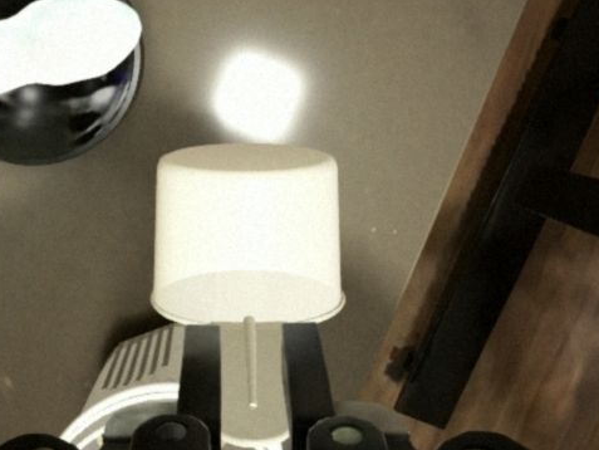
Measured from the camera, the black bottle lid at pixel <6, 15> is 34 centimetres away.
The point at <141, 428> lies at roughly 13 centimetres from the camera.
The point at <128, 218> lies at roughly 40 centimetres from the camera.
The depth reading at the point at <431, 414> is 134 centimetres.
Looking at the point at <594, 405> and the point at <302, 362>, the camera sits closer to the point at <302, 362>.
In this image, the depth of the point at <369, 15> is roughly 40 centimetres.
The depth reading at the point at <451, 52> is 41 centimetres.
